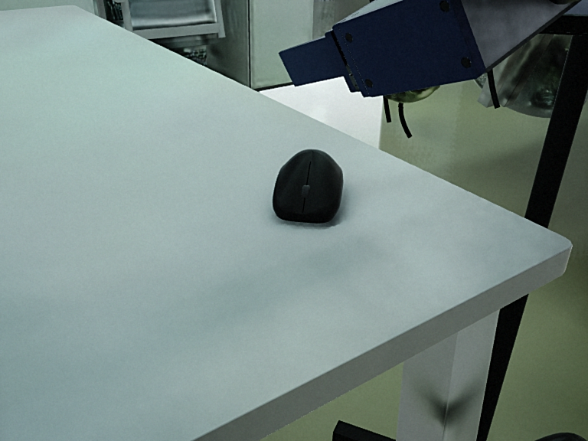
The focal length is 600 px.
1. Camera-to-black wireless computer mouse at (303, 195) range?
47.7 cm
2. is point (336, 187) more distant from the lens than point (515, 34)
Yes or no?
yes
3. How far does point (396, 56) lie from the point of view of this shot?
30.1 cm
4. What's the depth to point (460, 66)?
27.5 cm
5. What's the z-distance of point (432, 29) from the camera?
27.4 cm
